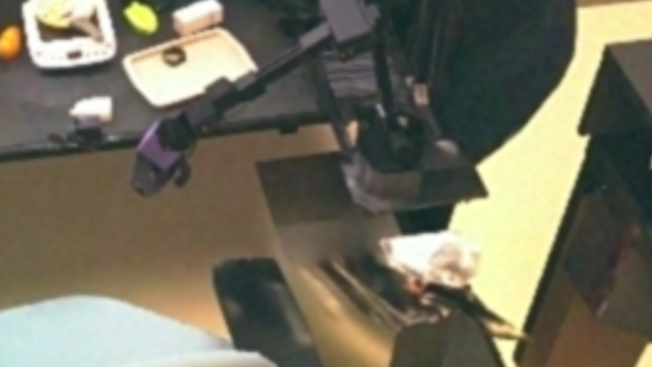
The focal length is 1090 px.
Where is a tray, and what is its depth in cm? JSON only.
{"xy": [157, 75], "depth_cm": 202.0}
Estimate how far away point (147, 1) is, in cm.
214.2
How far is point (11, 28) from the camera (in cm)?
202.9
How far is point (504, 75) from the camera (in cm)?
187.1
